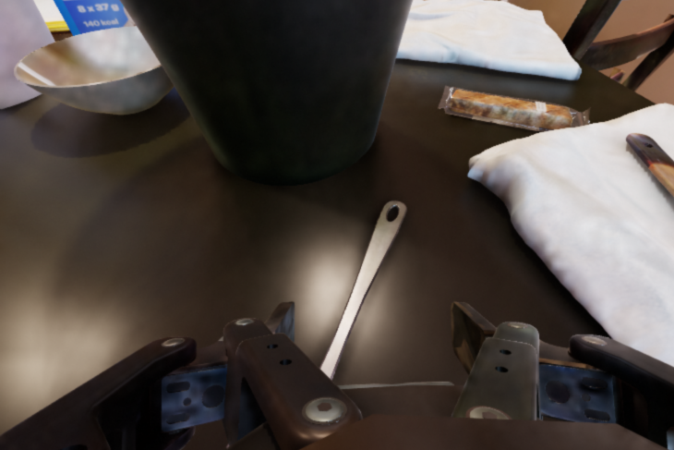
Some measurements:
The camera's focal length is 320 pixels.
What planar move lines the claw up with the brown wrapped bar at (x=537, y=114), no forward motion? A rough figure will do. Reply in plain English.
The end effector points straight at the brown wrapped bar at (x=537, y=114) after shifting 0.18 m right and 0.15 m up.
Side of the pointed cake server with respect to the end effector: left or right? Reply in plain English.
The pointed cake server is positioned to the gripper's left.
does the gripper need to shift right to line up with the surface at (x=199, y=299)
no
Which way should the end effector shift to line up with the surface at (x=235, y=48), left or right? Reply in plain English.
The side of the gripper that the surface at (x=235, y=48) is on is the left.
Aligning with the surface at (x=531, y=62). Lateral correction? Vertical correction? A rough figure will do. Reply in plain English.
To face the surface at (x=531, y=62) head-on, the hand should translate 0.23 m right and 0.25 m up.
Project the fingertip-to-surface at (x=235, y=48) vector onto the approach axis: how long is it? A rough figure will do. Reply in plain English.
The axial distance from the jaws to the surface at (x=235, y=48) is 0.03 m.
